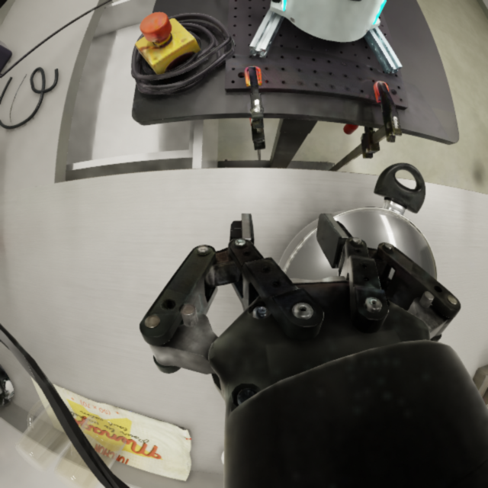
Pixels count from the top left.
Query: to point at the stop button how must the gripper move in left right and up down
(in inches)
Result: left 5.2, then up 6.9
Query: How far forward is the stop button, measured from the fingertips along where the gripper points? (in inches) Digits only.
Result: 8.8
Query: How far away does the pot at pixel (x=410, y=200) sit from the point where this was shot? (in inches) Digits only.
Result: 10.6
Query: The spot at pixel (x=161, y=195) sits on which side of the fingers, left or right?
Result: left
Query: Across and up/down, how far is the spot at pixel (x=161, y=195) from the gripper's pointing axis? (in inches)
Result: left 6.3, then down 2.2
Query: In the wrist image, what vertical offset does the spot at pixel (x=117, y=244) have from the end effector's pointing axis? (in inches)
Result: down 5.2
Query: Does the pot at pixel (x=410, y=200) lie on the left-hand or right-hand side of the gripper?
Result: right
